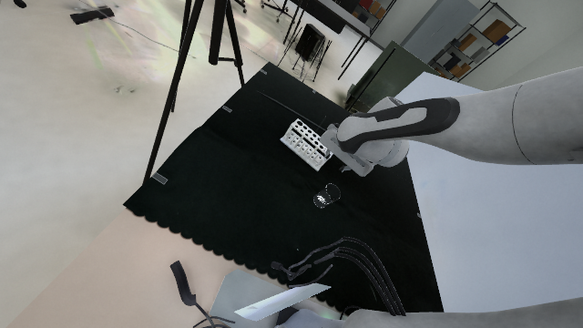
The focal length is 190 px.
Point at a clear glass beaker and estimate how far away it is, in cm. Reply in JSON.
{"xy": [330, 191], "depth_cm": 77.7}
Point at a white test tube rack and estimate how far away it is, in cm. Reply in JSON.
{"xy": [312, 160], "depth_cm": 87.7}
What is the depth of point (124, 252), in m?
0.458
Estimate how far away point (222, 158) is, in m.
0.709
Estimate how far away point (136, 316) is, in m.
0.412
